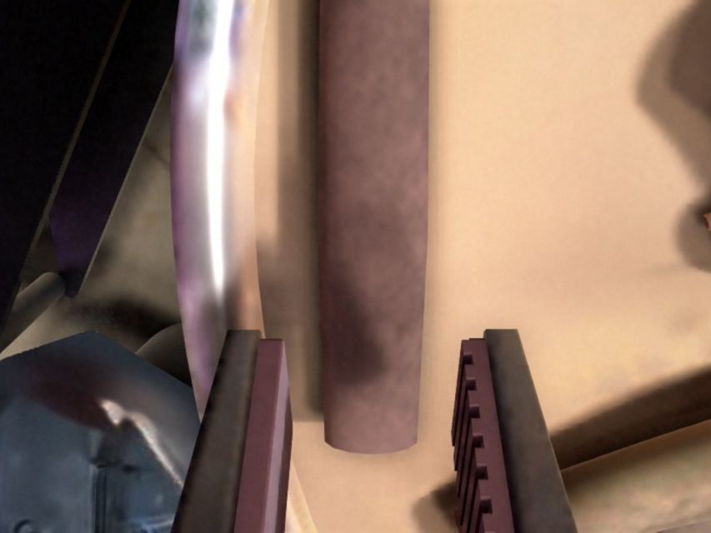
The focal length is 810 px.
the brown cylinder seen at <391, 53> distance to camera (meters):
0.12
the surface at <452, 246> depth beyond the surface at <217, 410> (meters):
0.05
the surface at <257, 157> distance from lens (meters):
0.13
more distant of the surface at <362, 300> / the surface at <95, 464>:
surface at <95, 464>
